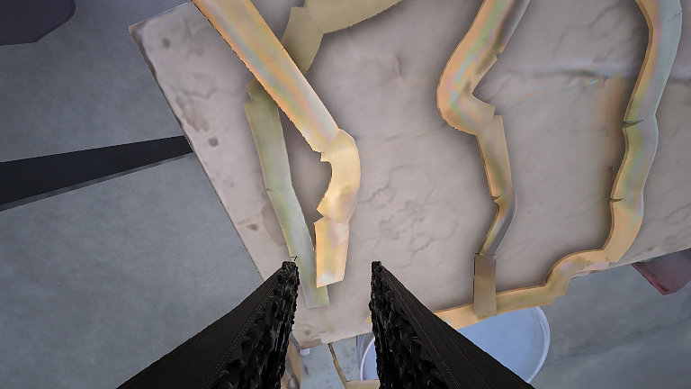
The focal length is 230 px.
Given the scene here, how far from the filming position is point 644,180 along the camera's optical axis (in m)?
0.154

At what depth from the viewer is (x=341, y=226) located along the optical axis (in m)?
0.162

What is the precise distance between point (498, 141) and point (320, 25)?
120 mm

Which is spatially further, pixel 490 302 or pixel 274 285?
pixel 490 302

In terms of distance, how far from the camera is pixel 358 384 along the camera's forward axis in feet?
1.195

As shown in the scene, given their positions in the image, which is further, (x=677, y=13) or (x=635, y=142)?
(x=635, y=142)

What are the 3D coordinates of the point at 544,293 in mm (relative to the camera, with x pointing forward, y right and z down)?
(183, 159, 78)

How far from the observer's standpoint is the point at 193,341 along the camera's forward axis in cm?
4.4

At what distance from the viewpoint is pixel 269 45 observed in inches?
4.37

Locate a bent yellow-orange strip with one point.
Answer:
[273,56]

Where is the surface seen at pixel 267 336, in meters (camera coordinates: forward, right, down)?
(0.056, -0.019, 0.034)

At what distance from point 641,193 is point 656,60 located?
3.29 inches

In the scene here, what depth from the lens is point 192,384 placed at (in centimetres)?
3.5

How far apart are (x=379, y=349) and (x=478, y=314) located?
14.7 centimetres

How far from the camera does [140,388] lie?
34 mm

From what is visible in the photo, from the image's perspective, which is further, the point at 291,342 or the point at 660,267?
the point at 291,342

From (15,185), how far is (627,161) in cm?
54.9

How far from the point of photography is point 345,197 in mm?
155
